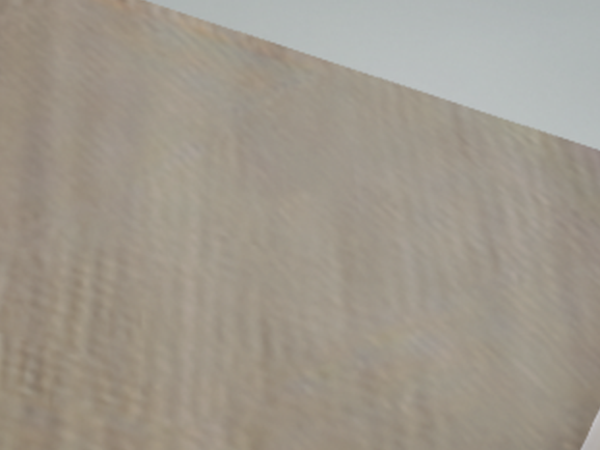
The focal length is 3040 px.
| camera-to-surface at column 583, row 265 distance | 23 inches. |
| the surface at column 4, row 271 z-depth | 19 inches. |
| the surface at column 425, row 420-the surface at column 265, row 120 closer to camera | The surface at column 425, row 420. |
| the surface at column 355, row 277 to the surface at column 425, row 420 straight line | 2 inches. |
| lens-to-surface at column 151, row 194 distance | 21 inches. |
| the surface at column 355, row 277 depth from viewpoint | 21 inches. |
